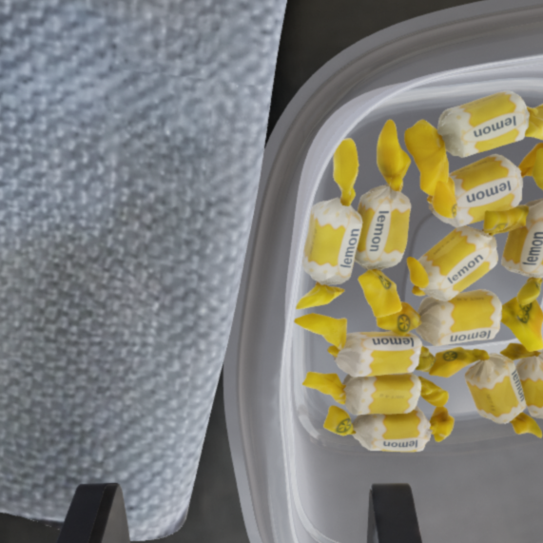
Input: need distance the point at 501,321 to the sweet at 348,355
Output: 5.3 centimetres.
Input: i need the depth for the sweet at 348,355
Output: 22.3 centimetres.
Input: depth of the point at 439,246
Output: 21.8 centimetres.
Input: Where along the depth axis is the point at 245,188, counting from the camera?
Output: 19.7 centimetres.
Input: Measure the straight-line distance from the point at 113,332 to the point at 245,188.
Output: 5.8 centimetres.
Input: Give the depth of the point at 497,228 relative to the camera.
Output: 20.9 centimetres.
